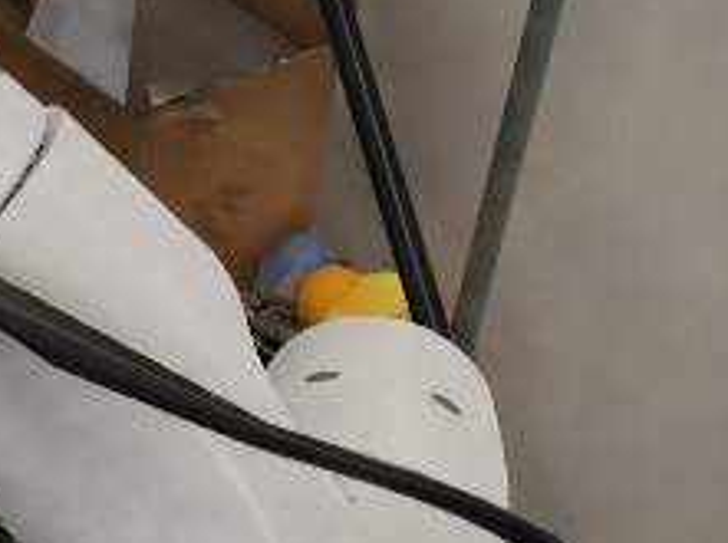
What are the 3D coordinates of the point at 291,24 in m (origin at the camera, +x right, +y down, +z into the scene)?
(-0.056, -0.191, 1.483)

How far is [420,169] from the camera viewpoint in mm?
1597

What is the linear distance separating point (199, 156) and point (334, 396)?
2.395 ft

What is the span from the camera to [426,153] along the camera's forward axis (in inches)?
62.42

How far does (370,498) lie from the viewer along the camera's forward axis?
634 millimetres

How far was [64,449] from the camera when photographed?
58.1 centimetres

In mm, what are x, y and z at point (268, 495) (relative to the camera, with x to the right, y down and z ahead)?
(-29, 69, 590)

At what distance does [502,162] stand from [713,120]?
0.151 metres

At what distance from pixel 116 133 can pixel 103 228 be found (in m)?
0.785

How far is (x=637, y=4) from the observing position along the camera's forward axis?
138.7 centimetres

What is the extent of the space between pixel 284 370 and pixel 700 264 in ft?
2.496

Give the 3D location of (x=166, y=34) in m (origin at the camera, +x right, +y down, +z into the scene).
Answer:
(-0.151, -0.182, 1.465)

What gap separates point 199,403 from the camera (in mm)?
542

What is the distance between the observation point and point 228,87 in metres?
1.379

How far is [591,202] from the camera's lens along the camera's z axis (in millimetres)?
1477

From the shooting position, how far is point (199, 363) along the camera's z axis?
1.943 ft
